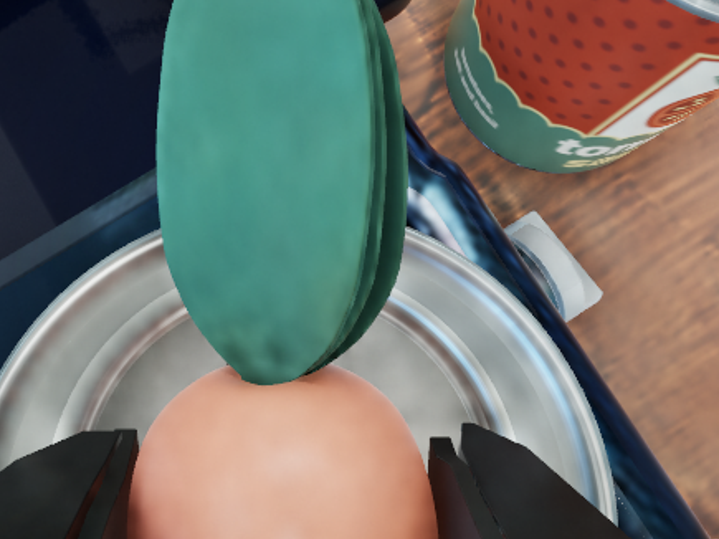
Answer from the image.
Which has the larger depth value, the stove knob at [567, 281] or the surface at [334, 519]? stove knob at [567, 281]
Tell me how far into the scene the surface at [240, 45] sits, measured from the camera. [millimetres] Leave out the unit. 67
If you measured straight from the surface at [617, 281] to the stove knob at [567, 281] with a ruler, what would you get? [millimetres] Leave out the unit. 42
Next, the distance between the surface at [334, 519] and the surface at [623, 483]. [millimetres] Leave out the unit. 98
